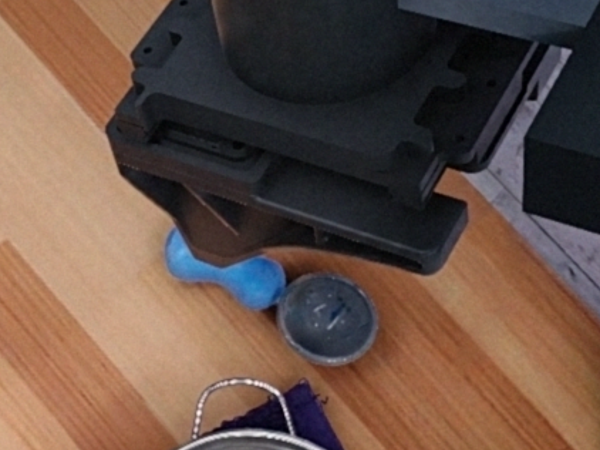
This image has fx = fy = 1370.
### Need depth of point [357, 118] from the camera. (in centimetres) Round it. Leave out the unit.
35

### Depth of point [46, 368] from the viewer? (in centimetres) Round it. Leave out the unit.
47

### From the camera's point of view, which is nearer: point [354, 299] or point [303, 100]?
point [303, 100]

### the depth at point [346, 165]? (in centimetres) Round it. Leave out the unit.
35

